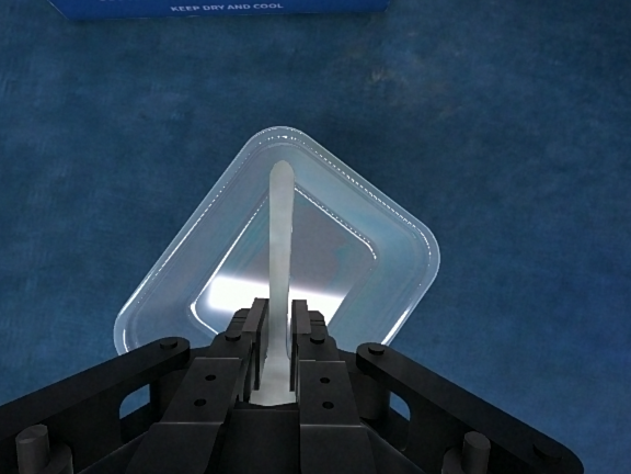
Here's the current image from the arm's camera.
The camera sees pixel column 494, row 413 at a depth of 8.2 cm.
The distance from pixel column 331, row 370 to pixel column 20, row 410 is 6.8 cm.
Pixel column 224, row 461 has a depth from the camera of 6.5 cm.
Relative to the camera, pixel column 295, row 323 sits at a depth of 12.8 cm.
In camera coordinates, pixel column 283, row 308 has a depth of 14.5 cm.
